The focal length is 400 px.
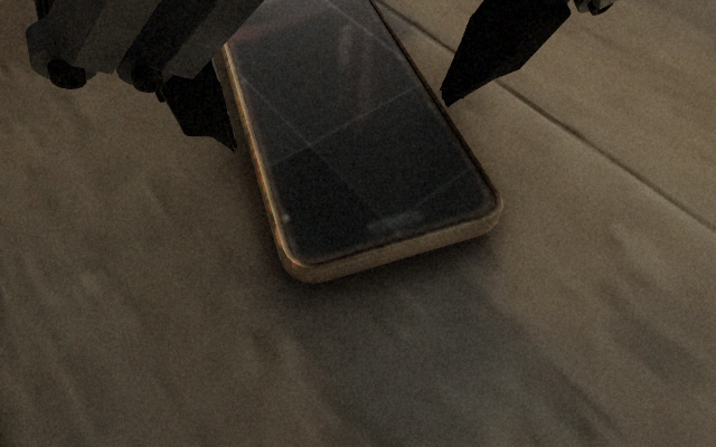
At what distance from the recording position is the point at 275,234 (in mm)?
124

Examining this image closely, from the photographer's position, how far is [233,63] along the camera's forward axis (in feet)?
0.54

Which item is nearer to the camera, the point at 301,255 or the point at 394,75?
the point at 301,255

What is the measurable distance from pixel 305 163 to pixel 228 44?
0.245ft

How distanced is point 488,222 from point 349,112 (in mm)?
66

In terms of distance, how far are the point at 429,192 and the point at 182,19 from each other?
0.299 feet

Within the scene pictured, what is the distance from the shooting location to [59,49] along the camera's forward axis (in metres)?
0.07

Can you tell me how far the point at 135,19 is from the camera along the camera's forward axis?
2.27 inches

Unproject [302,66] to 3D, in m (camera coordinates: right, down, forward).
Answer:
(-0.023, -0.065, 0.167)

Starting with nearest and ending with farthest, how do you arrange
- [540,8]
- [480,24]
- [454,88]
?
[540,8] < [480,24] < [454,88]

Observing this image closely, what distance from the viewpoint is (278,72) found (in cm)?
16.4

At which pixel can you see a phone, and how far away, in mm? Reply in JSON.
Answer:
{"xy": [403, 192], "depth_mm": 135}

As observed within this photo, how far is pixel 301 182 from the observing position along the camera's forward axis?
13.5 cm

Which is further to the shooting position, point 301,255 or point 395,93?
point 395,93

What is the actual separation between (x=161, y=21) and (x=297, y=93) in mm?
91

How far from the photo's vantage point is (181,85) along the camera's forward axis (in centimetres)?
9.0

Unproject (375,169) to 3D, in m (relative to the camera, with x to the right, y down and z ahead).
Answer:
(0.006, -0.019, 0.140)

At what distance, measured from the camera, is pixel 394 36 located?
18.0cm
